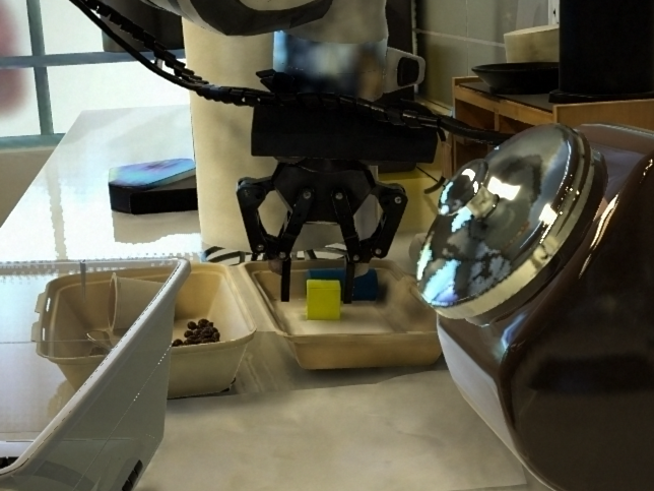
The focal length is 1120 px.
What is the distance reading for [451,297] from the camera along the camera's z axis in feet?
1.965

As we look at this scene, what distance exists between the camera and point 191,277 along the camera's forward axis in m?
1.001

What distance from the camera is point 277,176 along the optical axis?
89.1 centimetres

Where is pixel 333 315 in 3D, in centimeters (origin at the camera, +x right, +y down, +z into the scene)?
(0.6, 5.9, 93.7)

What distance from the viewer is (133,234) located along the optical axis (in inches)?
53.37

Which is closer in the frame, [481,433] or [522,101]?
[481,433]

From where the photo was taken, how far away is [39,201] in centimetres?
160.1

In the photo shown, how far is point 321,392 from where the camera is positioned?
79.3cm

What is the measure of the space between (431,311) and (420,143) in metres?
0.161

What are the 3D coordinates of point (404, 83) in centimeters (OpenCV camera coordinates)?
(6.2, -12.9, 89.3)

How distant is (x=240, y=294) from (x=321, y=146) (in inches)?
6.44

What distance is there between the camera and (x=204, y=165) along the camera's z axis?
1.034m

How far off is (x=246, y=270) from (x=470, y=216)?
0.382 meters

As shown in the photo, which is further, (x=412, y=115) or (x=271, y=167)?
(x=271, y=167)

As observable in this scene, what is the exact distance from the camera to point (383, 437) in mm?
713

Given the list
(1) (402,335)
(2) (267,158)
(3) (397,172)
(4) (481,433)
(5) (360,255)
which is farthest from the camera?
(3) (397,172)

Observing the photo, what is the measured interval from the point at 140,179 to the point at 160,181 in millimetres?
28
